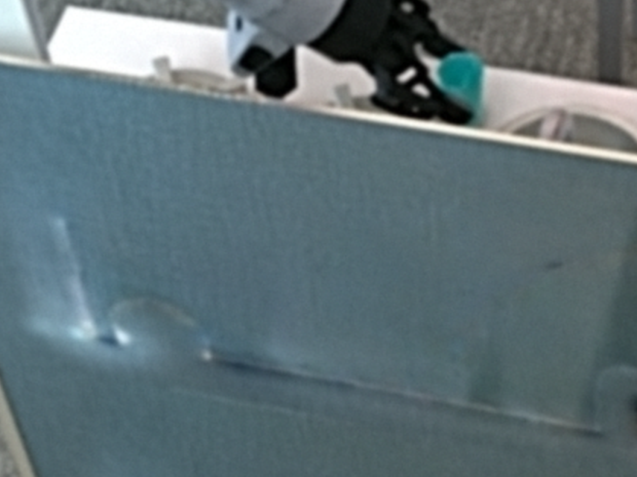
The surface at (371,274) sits 1.55 m from the camera.
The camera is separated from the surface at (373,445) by 1.74 m.
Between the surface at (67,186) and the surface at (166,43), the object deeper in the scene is the surface at (166,43).
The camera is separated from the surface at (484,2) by 2.58 m.
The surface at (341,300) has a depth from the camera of 1.59 m.
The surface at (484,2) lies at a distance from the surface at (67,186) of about 1.11 m.
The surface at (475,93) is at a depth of 1.75 m.
